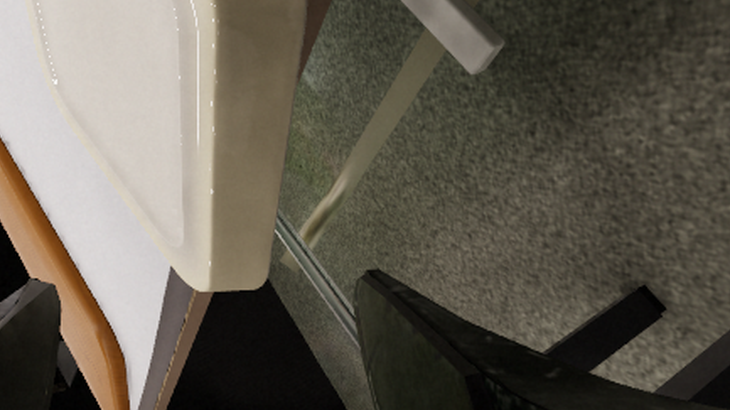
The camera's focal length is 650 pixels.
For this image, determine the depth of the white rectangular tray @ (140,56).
Around 6.5in
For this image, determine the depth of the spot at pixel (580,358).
Around 34.2in
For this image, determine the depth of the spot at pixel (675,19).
Around 31.2in
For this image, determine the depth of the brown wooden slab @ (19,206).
Around 21.0in
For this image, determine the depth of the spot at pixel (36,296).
Around 4.6in
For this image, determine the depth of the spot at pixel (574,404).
Around 3.2in
